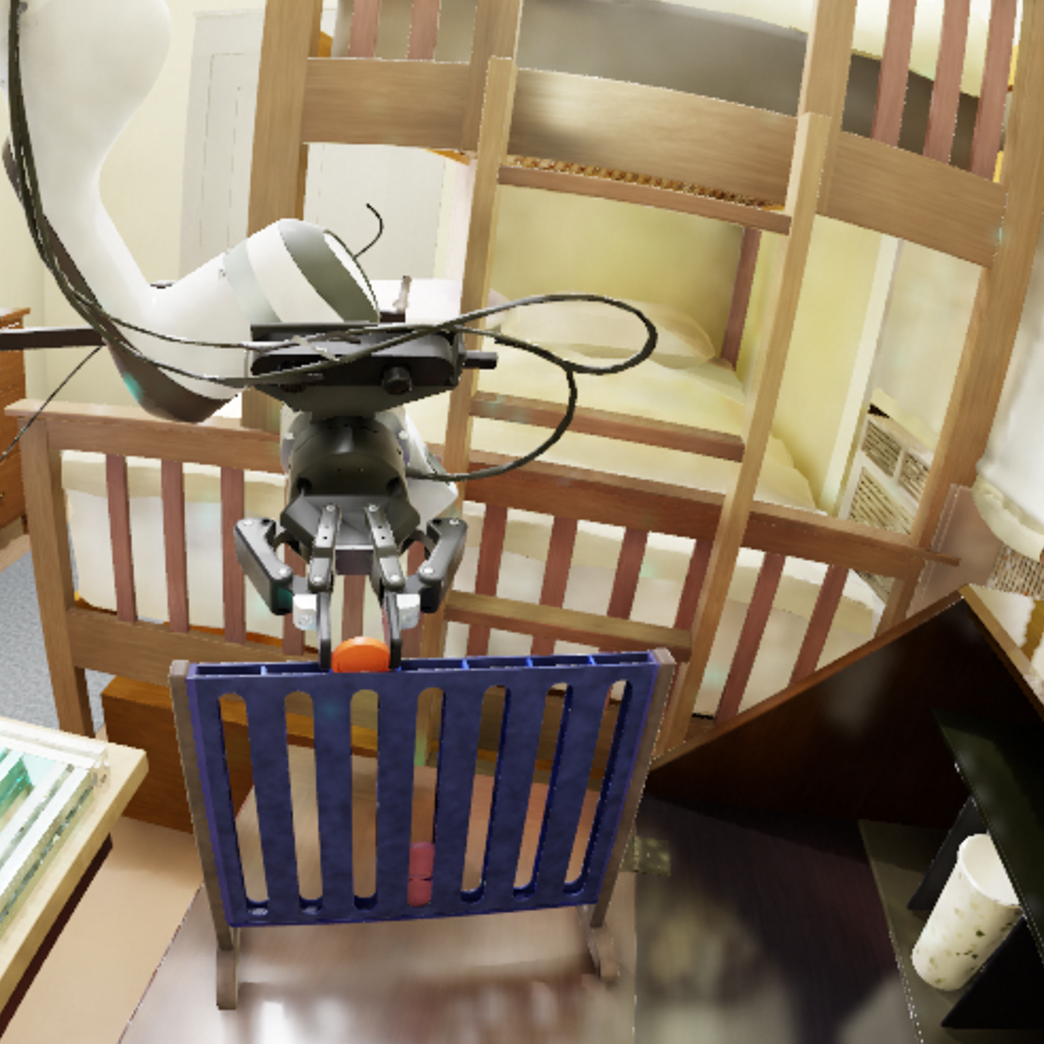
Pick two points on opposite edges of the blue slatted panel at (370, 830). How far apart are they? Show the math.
Physical span ≈ 27.0 cm
Endpoints: (195, 835), (631, 825)
Apparent span = sqrt((631 - 195)^2 + (835 - 825)^2) = 436 px
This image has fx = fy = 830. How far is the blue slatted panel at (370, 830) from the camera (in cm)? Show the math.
Distance from the camera = focal length * physical span / apparent span = 830 * 27.0 / 436 = 51.4 cm
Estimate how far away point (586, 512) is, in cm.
115.4
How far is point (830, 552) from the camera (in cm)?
112.4
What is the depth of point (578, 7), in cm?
92.6
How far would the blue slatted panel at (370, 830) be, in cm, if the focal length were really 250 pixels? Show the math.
Distance from the camera = focal length * physical span / apparent span = 250 * 27.0 / 436 = 15.5 cm
